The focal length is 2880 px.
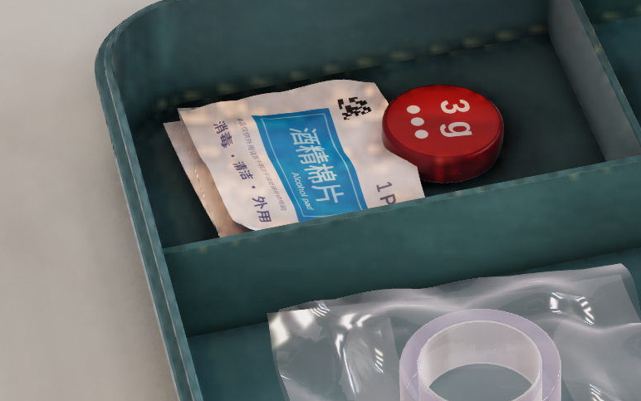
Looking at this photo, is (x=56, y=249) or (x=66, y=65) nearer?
(x=56, y=249)

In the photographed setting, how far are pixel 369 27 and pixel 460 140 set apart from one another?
0.04m

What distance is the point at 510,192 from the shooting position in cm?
60.1

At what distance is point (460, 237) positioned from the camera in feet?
1.99

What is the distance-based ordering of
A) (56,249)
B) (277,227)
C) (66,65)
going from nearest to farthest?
(277,227)
(56,249)
(66,65)

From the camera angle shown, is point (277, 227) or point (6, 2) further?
point (6, 2)

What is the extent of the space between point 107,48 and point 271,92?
49 mm

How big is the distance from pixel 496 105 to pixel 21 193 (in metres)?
0.11

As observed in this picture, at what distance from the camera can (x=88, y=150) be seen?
65.8cm

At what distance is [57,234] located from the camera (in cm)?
63.8

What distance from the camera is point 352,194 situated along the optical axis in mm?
629

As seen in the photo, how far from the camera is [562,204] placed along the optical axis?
60.6 cm

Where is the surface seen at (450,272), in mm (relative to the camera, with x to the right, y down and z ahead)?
(28, 15, 612)

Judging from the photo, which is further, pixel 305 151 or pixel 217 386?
pixel 305 151

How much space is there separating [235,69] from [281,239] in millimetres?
77

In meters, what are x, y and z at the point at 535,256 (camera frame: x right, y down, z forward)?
(0.046, 0.012, 0.615)

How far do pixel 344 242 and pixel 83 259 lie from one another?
0.07 m

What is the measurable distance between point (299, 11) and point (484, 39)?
0.05 metres

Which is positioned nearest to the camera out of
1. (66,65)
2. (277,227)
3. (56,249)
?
(277,227)

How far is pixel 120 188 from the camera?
64.8cm

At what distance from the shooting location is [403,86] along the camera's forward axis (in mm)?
664

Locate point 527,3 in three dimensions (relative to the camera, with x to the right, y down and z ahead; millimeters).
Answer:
(48, -46, 668)

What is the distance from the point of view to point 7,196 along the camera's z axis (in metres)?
0.65
